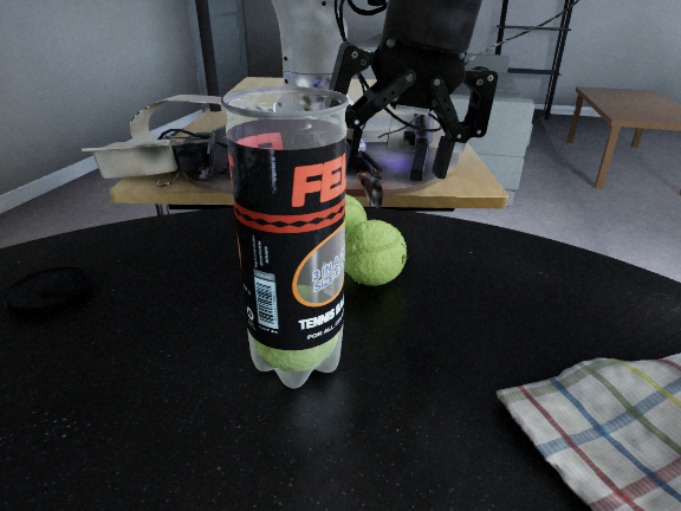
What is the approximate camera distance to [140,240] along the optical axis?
0.587 meters

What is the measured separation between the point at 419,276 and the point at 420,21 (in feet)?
0.834

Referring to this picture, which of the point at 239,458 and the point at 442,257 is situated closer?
the point at 239,458

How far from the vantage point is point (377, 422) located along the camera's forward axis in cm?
34.1

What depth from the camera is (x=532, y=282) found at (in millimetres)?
505

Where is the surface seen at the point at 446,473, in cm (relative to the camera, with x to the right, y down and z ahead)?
(6.8, 14.1, 30.4)

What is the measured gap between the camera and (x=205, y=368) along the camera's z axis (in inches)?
15.38

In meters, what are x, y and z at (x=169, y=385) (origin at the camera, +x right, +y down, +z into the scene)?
(-0.134, 0.101, 0.375)

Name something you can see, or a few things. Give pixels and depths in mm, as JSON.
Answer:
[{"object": "tennis ball", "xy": [384, 259], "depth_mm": 460}, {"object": "black lid", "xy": [45, 292], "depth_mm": 473}, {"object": "clear tube", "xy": [297, 256], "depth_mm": 303}]

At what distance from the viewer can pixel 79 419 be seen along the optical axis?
1.134 feet

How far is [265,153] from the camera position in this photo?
0.270 metres

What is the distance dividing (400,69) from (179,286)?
0.305m

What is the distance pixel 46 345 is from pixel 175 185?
458 mm

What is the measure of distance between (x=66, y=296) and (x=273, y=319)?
0.258 metres

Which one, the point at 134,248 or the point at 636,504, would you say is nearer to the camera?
the point at 636,504

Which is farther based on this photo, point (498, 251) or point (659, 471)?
point (498, 251)

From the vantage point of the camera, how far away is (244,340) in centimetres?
42.2

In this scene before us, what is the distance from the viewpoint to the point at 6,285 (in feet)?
1.638
